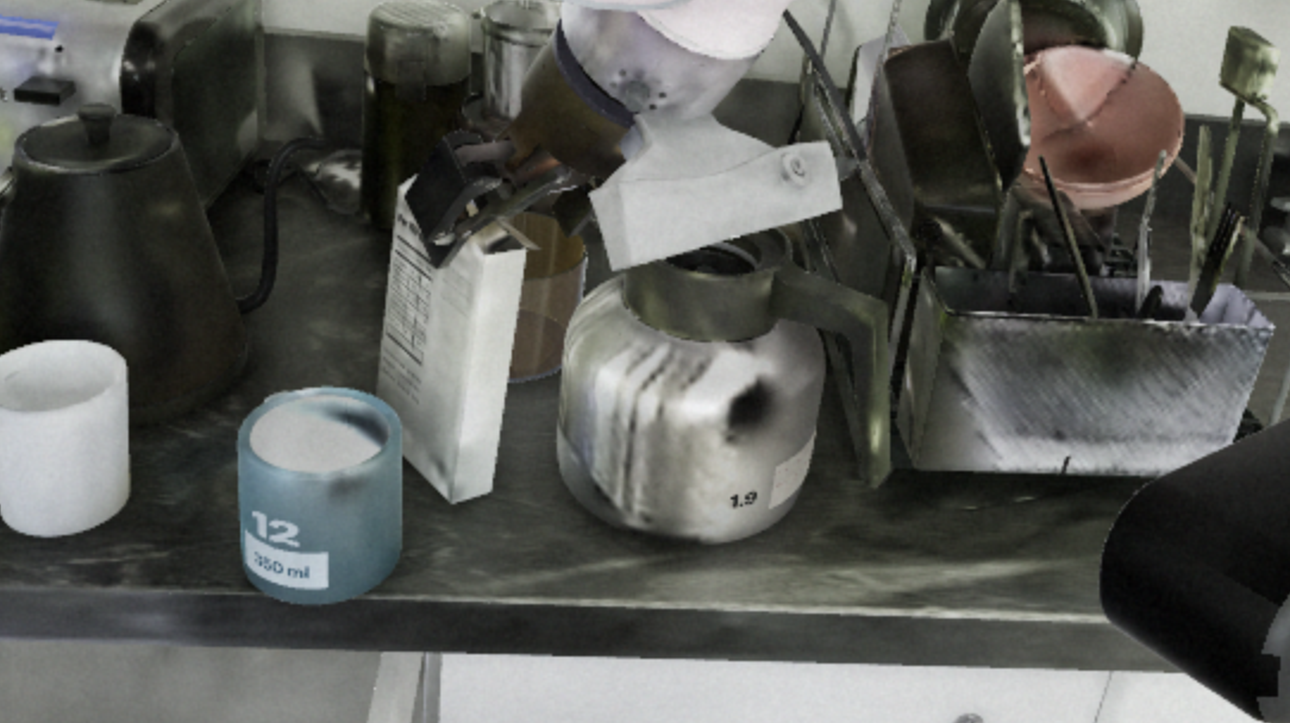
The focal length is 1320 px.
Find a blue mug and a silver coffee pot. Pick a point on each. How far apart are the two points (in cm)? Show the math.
Blue mug: pixel (343, 550), depth ~ 68.7 cm
Silver coffee pot: pixel (705, 362), depth ~ 75.0 cm
Gap across the image ~ 20.6 cm
Depth gap = 75.0 - 68.7 = 6.3 cm
Distance = sqrt(gap across the image**2 + depth gap**2) = sqrt(20.6**2 + 6.3**2) = 21.5 cm
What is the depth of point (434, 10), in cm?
105.6
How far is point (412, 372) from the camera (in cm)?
79.9
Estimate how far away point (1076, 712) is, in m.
0.812
